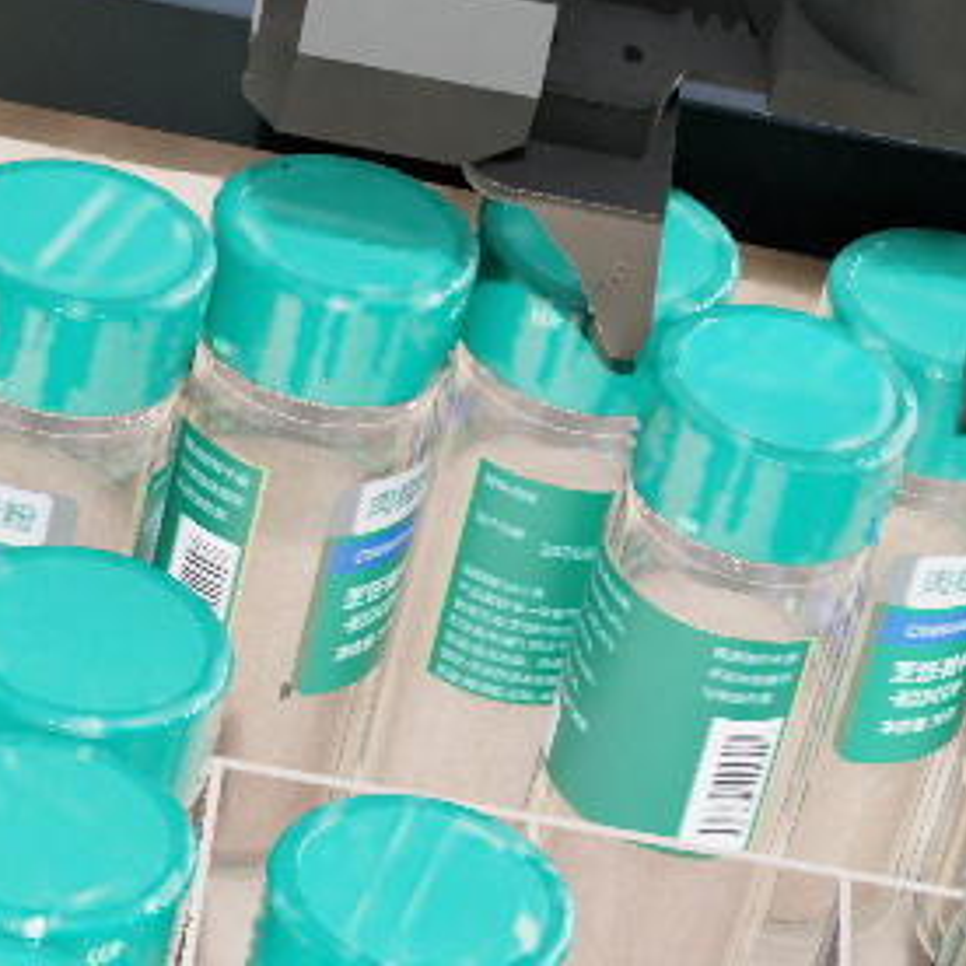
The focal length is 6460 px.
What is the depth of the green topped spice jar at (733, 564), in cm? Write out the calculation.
True size ≈ 8.4 cm
Endpoints: (654, 836), (808, 312)
Size in pixels = √((808 − 654)² + (836 − 312)²) = 546 px
Distance from the camera = focal length × true size ÷ size in pixels = 6460 × 8.4 ÷ 546 = 99.4 cm
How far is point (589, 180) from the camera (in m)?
0.90
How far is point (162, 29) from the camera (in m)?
1.00
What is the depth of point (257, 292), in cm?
97.0
